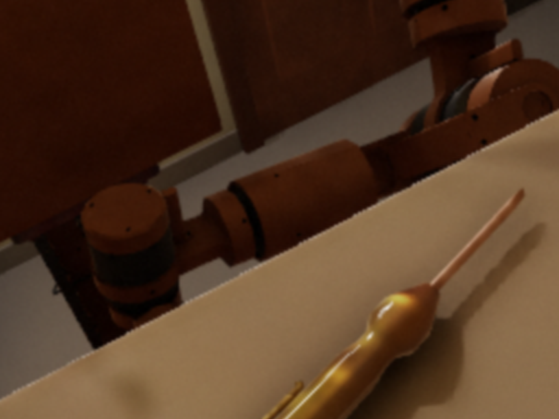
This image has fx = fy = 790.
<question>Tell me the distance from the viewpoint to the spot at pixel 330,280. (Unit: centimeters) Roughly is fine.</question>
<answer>22</answer>
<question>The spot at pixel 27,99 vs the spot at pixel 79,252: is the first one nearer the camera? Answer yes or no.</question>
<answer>Yes</answer>
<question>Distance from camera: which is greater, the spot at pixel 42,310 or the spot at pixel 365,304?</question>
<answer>spot at pixel 42,310</answer>
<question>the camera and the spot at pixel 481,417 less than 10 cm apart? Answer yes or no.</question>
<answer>No</answer>
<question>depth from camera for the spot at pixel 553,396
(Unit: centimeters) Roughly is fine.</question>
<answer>18</answer>
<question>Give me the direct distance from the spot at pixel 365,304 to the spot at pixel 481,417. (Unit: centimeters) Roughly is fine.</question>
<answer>4</answer>
